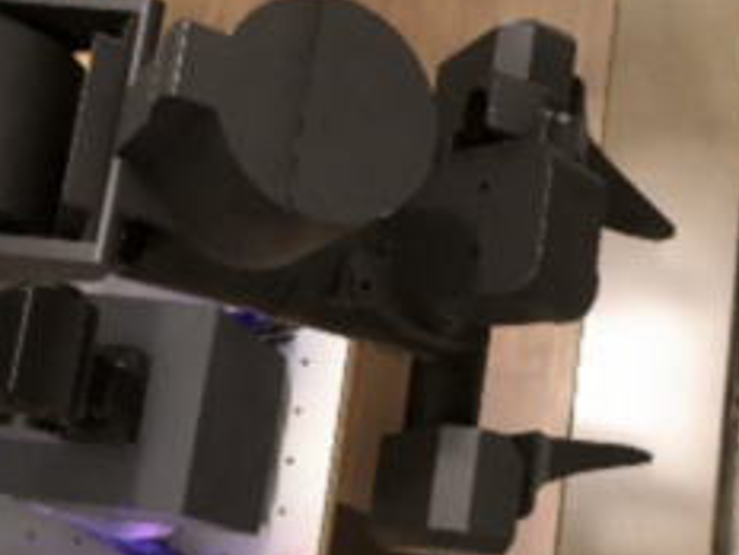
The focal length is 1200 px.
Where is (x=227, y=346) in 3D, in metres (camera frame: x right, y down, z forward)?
(-0.095, 0.048, 0.836)

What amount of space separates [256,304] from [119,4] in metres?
0.096

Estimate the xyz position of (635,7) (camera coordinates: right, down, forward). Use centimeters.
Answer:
(17.9, -18.0, 80.7)

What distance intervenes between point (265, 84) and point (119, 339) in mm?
557

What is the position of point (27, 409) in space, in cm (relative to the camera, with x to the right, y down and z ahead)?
(-18.0, 7.1, 66.4)

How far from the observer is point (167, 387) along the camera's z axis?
2.647ft

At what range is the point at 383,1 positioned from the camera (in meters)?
1.907

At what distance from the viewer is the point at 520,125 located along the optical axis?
35.5cm

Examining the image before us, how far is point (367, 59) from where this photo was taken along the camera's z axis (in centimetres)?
30.3

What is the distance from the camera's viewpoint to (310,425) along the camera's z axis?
3.170 ft

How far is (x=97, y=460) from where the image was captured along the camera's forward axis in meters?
0.803

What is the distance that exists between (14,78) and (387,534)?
0.594 feet

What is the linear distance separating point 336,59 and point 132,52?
67 millimetres

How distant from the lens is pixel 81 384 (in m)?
0.692

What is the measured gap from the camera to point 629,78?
79.4 cm

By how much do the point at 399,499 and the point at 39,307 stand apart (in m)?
0.326

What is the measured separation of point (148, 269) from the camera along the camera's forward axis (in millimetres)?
366

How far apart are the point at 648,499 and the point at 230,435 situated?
0.988ft
